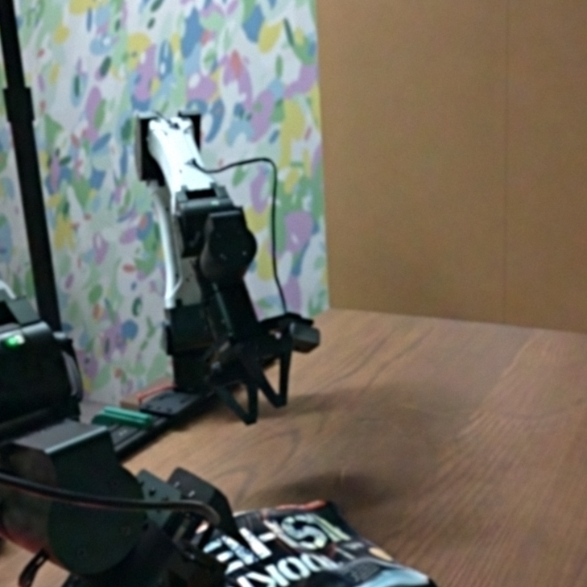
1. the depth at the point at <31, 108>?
Roughly 2.8 ft.
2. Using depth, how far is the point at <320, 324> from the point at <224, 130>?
About 3.7 ft.
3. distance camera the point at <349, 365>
I'd estimate 4.3 ft.
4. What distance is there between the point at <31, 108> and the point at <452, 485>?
It comes to 2.2 ft.
